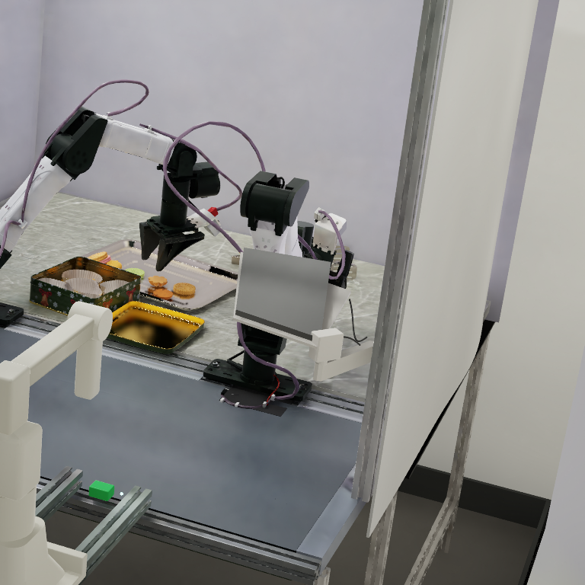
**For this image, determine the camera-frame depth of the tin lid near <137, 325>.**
276 cm

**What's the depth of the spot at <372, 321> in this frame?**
293 cm

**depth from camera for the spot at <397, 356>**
215 cm

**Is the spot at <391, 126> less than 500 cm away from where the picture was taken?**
Yes

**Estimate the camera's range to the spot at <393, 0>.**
304 cm

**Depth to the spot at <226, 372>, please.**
258 cm

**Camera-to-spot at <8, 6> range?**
317 cm

